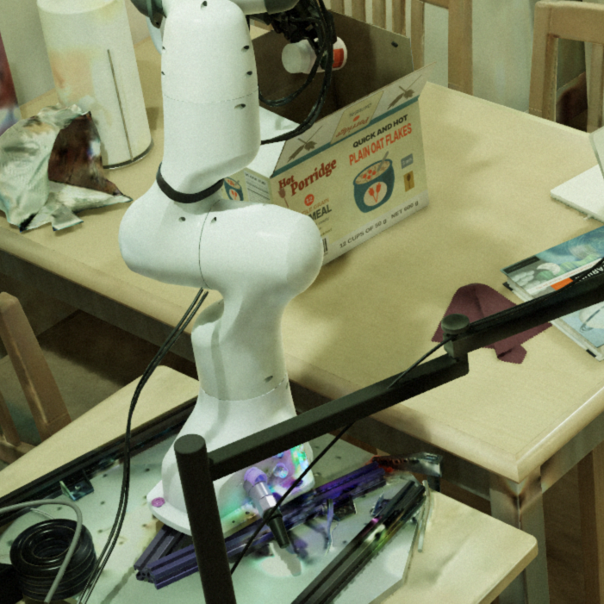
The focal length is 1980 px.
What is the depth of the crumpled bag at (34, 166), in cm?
330.6
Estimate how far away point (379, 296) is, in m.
2.887
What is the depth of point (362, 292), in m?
2.900
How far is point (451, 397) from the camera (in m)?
2.671
